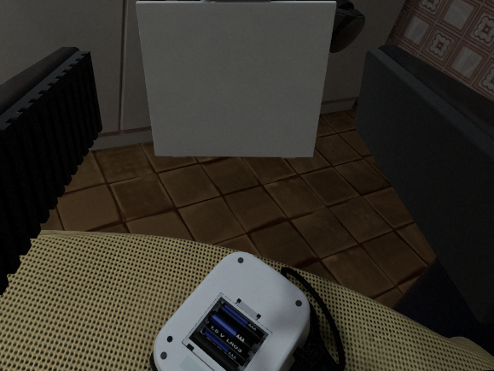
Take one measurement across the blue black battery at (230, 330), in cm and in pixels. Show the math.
Physical span ≈ 4.4 cm
Edges: (210, 314), (252, 349)
Apparent span = sqrt((252 - 210)^2 + (349 - 314)^2) = 55 px
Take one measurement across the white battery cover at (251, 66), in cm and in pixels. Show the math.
Physical span ≈ 5.4 cm
Edges: (143, 65), (326, 67)
Apparent span = sqrt((326 - 143)^2 + (67 - 65)^2) = 183 px
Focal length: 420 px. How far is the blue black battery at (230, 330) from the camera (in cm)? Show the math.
Distance = focal length * physical span / apparent span = 420 * 4.4 / 55 = 33.6 cm
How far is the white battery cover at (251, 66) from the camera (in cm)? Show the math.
Distance = focal length * physical span / apparent span = 420 * 5.4 / 183 = 12.4 cm
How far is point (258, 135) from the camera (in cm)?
13.9
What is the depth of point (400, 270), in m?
1.58
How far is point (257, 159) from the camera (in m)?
1.91
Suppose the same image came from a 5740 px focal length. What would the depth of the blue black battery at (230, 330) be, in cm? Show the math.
Distance = focal length * physical span / apparent span = 5740 * 4.4 / 55 = 459.2 cm
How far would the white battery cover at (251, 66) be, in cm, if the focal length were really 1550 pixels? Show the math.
Distance = focal length * physical span / apparent span = 1550 * 5.4 / 183 = 45.7 cm
